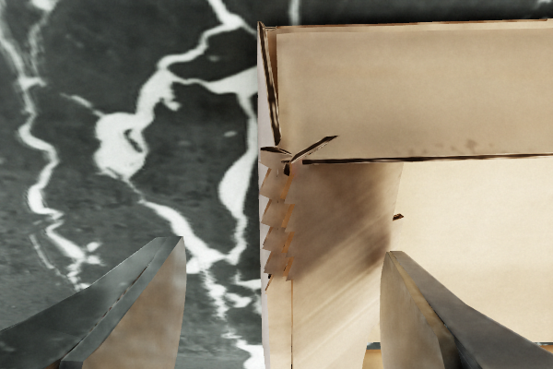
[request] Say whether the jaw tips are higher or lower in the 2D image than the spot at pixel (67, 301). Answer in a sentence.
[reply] In the 2D image, the jaw tips appear higher than the spot at pixel (67, 301).
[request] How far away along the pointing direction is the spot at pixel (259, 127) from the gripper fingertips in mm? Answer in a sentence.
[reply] That'd be 16mm.
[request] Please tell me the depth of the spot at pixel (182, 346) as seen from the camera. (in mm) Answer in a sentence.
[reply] It's roughly 225mm from the lens.
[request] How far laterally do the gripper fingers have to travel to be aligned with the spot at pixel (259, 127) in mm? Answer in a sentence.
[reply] That's 5mm left.
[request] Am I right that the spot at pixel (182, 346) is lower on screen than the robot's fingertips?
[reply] Yes.
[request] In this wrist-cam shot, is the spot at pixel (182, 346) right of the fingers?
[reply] No.
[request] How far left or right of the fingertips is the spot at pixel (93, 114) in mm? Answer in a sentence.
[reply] I'd say 40mm left.
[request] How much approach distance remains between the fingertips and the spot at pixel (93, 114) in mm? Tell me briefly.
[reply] About 19mm.
